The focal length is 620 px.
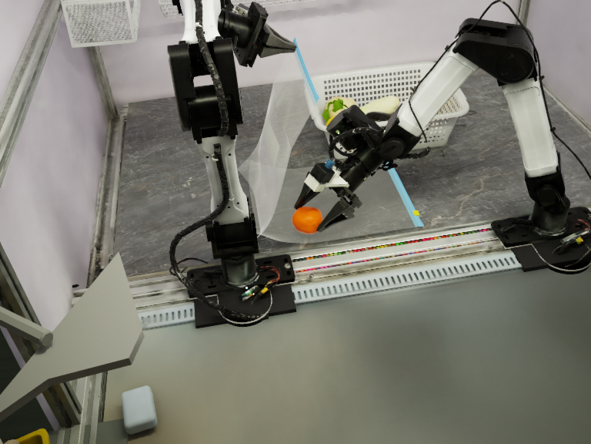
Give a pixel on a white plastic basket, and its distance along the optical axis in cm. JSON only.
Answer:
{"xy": [322, 77], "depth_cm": 154.4}

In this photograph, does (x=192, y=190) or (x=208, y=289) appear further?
(x=192, y=190)

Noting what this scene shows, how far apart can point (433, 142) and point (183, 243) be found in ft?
2.047

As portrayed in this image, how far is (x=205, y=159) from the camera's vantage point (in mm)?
959

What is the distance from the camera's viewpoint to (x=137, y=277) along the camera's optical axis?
120.0cm

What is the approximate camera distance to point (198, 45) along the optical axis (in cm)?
85.5

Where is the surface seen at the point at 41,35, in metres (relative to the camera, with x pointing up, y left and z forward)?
(0.339, 0.462, 1.126)

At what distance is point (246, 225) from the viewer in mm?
1069

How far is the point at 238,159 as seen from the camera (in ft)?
4.853

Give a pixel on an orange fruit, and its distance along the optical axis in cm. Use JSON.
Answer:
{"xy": [301, 216], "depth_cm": 121.4}

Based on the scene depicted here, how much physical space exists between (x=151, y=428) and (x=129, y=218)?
532mm

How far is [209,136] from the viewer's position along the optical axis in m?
0.925

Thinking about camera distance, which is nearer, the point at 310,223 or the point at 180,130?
the point at 310,223

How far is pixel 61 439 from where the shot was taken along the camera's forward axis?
3.045 feet

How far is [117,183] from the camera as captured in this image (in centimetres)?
145.0

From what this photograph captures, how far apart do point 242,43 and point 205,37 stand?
0.808 feet

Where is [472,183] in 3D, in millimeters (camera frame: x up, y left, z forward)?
(83, -386, 1344)

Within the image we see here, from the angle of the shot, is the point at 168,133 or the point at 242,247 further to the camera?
the point at 168,133

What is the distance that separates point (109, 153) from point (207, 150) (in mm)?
775

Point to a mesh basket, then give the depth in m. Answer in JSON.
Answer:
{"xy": [135, 12], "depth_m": 1.410}

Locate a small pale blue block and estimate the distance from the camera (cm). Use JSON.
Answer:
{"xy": [134, 412], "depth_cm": 92.5}
